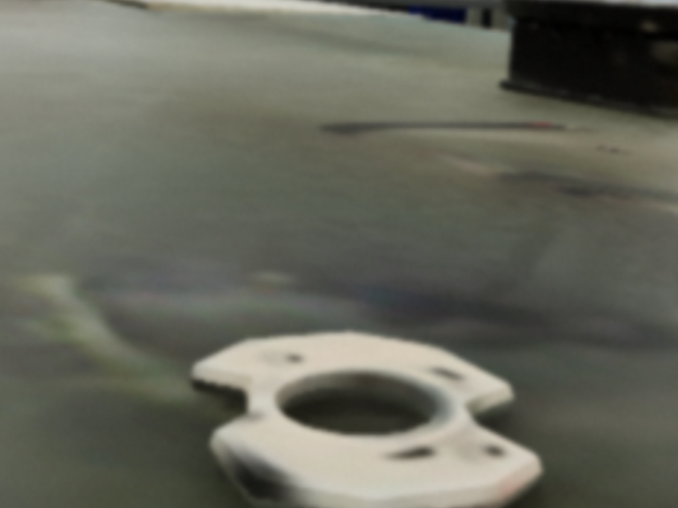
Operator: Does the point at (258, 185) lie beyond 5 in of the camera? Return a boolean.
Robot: True
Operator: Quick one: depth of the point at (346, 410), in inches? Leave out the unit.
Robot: 5.6
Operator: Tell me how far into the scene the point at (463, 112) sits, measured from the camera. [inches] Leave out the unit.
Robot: 17.0
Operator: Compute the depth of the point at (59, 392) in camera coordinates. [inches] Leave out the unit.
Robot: 5.6
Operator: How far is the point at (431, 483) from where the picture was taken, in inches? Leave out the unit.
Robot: 4.5
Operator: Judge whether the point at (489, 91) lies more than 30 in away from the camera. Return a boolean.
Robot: False
